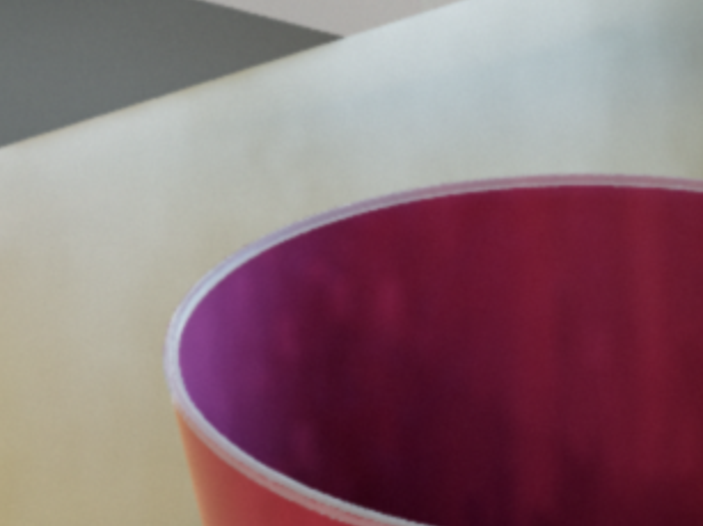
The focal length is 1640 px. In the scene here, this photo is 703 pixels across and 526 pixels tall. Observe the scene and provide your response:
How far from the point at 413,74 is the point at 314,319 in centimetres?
35.8

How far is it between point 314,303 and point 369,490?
24 mm

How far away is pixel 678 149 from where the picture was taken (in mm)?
450

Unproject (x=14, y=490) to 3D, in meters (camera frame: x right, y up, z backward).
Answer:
(-0.061, -0.041, -0.292)

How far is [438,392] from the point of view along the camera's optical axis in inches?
7.38

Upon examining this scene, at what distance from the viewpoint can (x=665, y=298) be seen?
18.5 cm

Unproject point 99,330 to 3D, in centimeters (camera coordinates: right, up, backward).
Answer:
(-5.5, -1.5, -35.5)

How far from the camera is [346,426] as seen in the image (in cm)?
18.2

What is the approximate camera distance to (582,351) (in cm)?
18.8

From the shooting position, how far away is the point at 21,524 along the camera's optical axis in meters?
0.28

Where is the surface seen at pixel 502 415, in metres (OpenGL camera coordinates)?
(0.018, -0.018, -0.190)

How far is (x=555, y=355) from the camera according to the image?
7.43 inches

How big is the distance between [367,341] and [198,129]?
310 mm

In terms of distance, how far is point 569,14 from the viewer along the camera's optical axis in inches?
23.20

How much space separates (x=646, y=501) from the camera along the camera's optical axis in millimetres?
191
